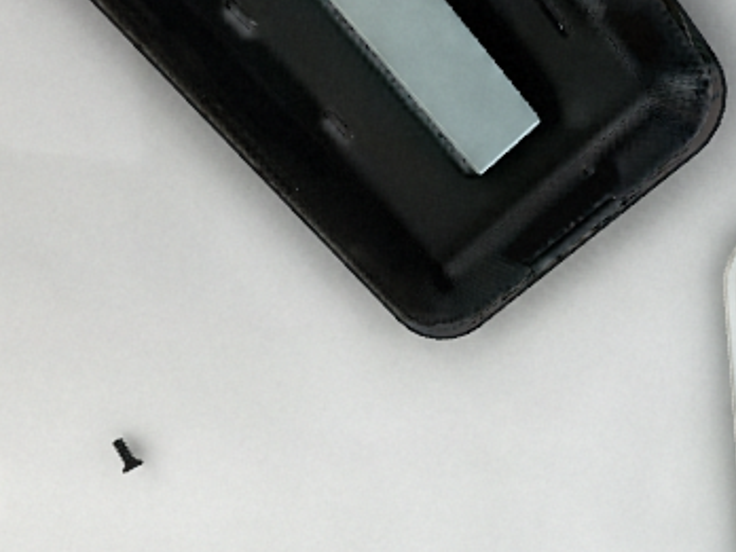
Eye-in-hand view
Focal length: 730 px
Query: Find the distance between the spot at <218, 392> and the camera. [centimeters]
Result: Approx. 13.6 centimeters
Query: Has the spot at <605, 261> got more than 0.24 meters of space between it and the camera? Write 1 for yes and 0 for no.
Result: 0
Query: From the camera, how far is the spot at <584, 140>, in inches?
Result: Approx. 4.3 inches
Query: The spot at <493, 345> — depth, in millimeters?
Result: Approx. 125 millimeters
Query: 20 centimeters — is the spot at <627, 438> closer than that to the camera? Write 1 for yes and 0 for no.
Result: 1
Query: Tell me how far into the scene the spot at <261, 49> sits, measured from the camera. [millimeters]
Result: Approx. 115 millimeters
